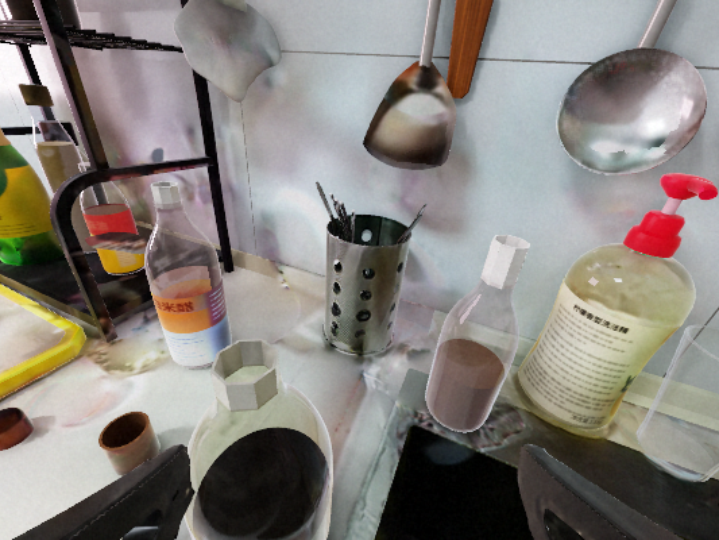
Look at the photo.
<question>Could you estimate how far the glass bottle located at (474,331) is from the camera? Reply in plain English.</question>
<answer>I'd say 256 mm.</answer>
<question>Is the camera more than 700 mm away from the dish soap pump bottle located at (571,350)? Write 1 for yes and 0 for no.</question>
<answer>0</answer>
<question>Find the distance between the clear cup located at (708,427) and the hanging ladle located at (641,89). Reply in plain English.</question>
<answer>They're about 296 mm apart.</answer>
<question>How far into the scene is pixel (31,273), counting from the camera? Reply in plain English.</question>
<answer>I'd estimate 452 mm.</answer>
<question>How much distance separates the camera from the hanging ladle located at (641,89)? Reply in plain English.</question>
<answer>Depth: 263 mm.</answer>
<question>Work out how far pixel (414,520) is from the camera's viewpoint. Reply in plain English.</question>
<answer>Looks like 373 mm.</answer>
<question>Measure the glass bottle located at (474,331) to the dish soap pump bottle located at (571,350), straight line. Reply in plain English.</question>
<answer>Just about 123 mm.</answer>
